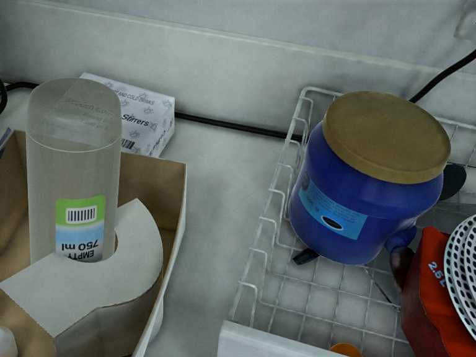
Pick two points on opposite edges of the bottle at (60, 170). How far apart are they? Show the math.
True size ≈ 8.6 cm
Edge pixels: (27, 172), (119, 168)
Size in the image = sqrt((119 - 27)^2 + (172 - 168)^2) = 92 px
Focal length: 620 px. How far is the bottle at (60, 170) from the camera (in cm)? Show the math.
Depth = focal length * true size / size in the image = 620 * 8.6 / 92 = 58.0 cm
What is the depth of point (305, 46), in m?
0.843
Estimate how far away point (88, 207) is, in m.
0.594
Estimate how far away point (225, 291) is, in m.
0.733
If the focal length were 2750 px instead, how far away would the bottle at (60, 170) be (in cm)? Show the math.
Depth = focal length * true size / size in the image = 2750 * 8.6 / 92 = 257.1 cm
